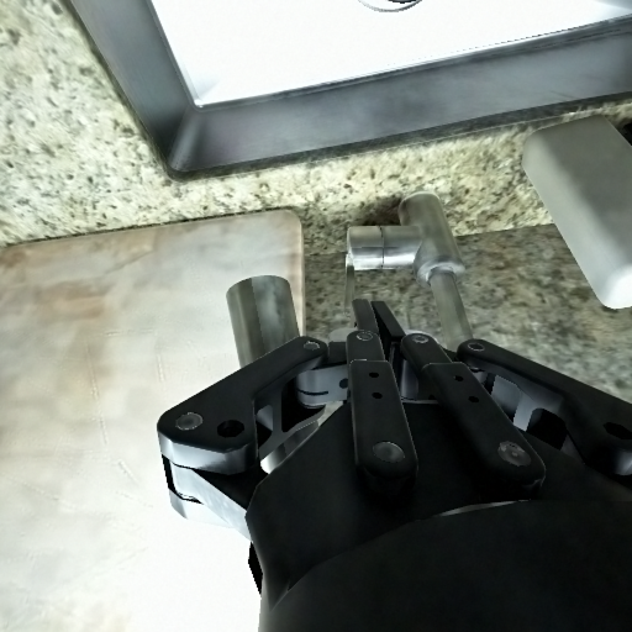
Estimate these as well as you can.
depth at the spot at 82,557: 11.3 inches.
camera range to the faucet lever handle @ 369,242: 13.9 inches.
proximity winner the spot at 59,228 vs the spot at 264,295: The spot at 264,295.
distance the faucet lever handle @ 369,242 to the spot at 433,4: 10.5 inches.
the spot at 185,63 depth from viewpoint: 16.7 inches.
